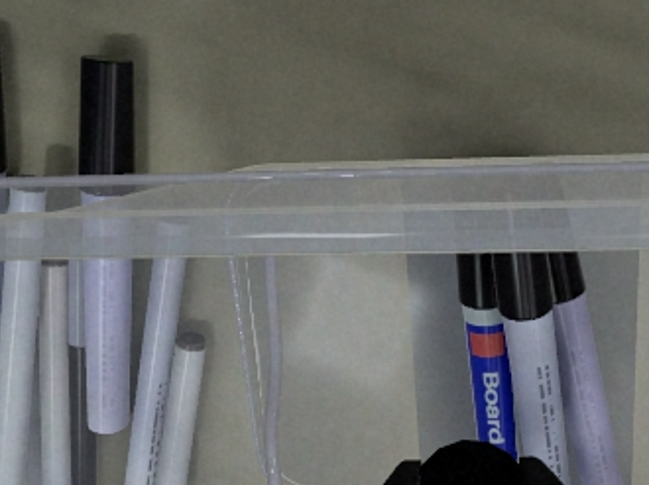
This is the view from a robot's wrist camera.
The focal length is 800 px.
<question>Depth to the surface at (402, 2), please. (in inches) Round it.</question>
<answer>That's 10 in.</answer>
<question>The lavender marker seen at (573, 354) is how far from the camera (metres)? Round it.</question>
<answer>It's about 0.25 m away.</answer>
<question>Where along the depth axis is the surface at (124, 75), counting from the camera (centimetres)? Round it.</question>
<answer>Depth: 27 cm.</answer>
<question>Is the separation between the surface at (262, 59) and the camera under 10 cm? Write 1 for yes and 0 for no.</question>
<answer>0</answer>
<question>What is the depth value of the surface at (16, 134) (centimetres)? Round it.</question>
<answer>30 cm, roughly.</answer>
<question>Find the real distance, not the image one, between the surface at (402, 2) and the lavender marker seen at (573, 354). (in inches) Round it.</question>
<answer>Approximately 5 in.</answer>
